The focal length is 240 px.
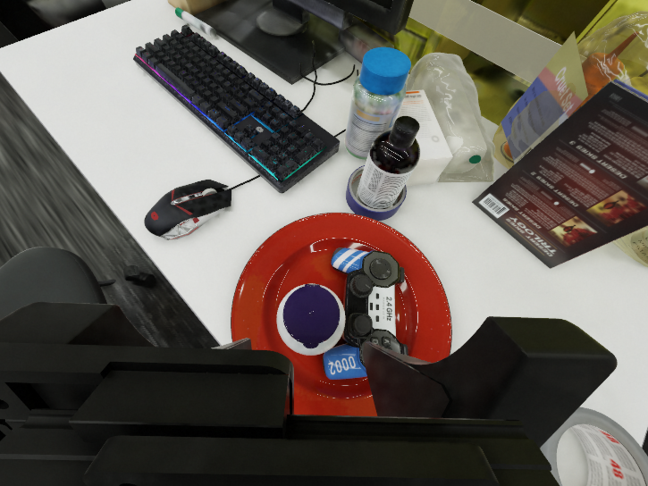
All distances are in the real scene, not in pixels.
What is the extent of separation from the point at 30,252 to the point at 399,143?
96.5 centimetres

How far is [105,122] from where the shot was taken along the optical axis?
1.335ft

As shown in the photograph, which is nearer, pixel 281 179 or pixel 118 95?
pixel 281 179

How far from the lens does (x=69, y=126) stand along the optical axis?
40.0 centimetres

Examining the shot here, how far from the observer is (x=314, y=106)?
44.9 cm

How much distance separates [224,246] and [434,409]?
312mm

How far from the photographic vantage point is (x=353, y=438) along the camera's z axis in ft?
0.119

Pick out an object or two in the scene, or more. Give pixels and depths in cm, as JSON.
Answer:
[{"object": "dark case", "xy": [613, 149], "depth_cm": 25.8}, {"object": "dark bottle", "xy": [391, 172], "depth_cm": 27.6}, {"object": "black lit keyboard", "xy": [250, 117], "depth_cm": 40.2}, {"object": "computer mouse", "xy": [188, 213], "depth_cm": 31.2}]

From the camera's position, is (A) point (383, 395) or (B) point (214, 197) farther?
(B) point (214, 197)

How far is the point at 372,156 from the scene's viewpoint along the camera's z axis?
11.04 inches

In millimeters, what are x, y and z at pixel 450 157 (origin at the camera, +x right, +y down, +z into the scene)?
(177, -120, 337)

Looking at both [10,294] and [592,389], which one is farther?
[10,294]

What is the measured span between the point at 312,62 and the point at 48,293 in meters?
0.835

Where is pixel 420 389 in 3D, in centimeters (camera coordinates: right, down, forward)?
(3.3, 5.1, 8.2)

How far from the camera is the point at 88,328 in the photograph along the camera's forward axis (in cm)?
4.5

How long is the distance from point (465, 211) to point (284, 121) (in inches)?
12.71

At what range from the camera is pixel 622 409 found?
0.276 meters

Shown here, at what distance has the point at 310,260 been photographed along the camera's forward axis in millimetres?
323
